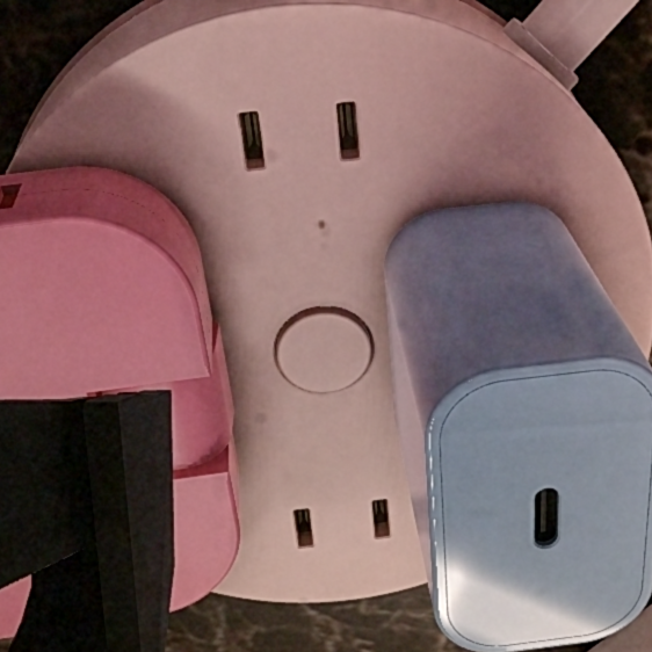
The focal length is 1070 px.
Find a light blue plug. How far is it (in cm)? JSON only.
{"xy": [560, 520], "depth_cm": 12.3}
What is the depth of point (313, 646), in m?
0.227
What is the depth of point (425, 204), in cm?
14.8
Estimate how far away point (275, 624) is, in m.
0.223
